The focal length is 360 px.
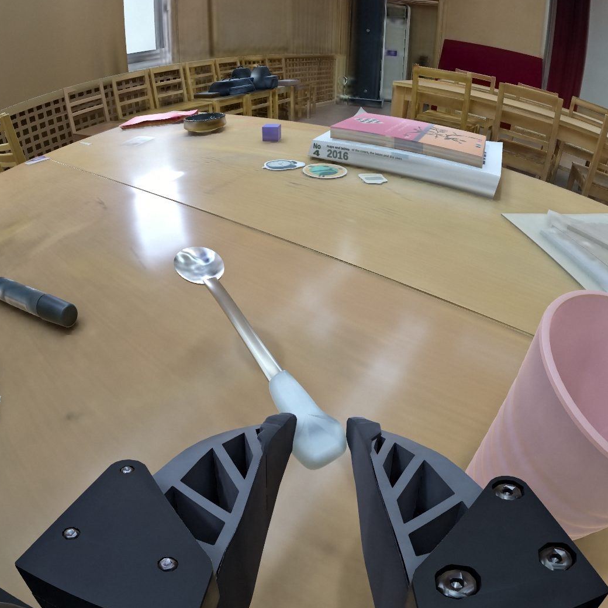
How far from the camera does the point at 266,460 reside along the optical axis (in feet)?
0.255

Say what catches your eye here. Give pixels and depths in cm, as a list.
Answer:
- red packet [171,118]: 78.3 cm
- long spoon [325,444]: 10.9 cm

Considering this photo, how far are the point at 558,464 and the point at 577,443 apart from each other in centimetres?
1.2

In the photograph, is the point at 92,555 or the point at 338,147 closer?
the point at 92,555

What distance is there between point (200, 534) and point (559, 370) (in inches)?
5.73

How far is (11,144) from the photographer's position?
0.822 meters

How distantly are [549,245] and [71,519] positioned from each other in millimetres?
425

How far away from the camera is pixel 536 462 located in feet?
0.267

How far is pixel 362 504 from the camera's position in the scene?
0.080m

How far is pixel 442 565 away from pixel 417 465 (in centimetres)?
3.6

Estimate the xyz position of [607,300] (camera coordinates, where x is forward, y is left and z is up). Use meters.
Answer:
(0.101, -0.114, -0.001)

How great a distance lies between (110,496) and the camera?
4.5 centimetres

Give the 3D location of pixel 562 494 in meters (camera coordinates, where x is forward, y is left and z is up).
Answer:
(0.073, -0.073, -0.056)

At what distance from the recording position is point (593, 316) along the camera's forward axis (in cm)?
10.6

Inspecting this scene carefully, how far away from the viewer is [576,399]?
0.127 m

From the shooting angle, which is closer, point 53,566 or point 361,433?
point 53,566

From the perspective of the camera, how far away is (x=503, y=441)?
0.104 metres
